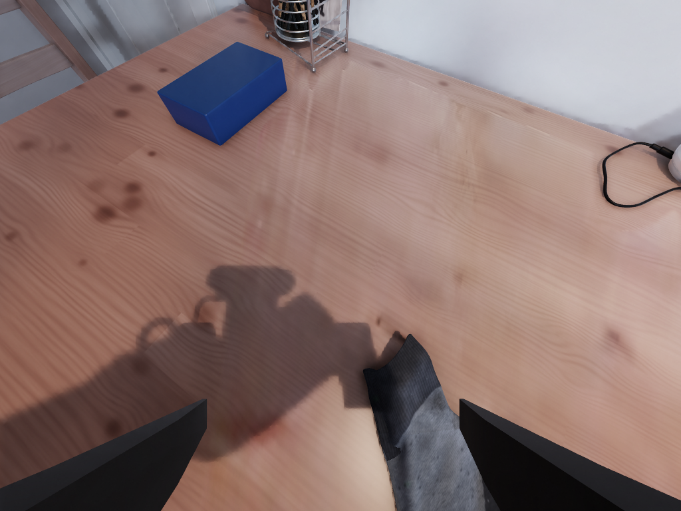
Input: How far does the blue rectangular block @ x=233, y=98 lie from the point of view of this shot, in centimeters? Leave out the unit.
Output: 31.2
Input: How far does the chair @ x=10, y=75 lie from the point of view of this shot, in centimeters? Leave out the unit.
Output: 62.7
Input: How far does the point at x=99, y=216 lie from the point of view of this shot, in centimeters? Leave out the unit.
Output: 27.9
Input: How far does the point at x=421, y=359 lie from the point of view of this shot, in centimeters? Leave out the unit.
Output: 18.8
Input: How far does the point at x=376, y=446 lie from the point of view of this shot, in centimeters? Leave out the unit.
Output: 19.1
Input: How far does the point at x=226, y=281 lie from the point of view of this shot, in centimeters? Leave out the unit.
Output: 24.8
